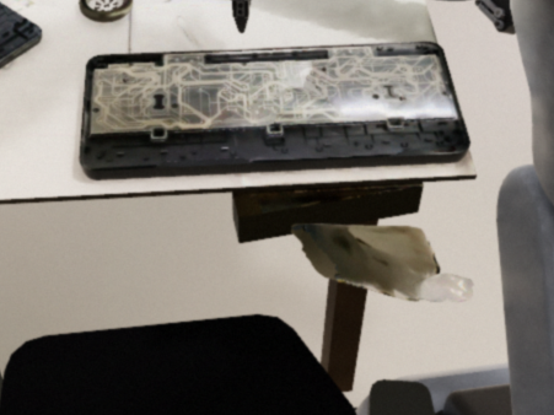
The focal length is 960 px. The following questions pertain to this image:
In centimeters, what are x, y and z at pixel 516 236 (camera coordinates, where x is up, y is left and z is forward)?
(-2.9, -23.9, 95.8)

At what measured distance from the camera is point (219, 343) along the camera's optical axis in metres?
1.268

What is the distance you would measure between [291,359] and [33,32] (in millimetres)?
544

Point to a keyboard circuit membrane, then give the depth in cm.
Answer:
[351,73], 119.4 cm

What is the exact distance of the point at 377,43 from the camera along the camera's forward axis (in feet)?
4.035

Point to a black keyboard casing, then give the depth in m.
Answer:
[311,151], 1.113 m

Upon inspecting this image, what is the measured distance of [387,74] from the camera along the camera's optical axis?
1.194 metres

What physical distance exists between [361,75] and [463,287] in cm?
29.2

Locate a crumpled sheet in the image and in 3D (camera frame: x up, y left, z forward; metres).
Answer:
[374, 249], at (-0.049, -0.113, 1.114)

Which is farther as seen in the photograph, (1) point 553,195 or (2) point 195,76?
(2) point 195,76

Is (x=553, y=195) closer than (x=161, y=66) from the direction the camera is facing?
Yes

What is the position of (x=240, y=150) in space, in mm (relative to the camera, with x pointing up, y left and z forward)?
(66, 43, 1112)

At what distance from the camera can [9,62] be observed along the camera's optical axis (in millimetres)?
1220

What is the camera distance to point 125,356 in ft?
4.108

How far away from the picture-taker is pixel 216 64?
1.200 m

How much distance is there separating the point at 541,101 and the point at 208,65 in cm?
52.2

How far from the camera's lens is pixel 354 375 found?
169.7 cm

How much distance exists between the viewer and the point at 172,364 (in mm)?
1247

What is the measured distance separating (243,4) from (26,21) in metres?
0.307
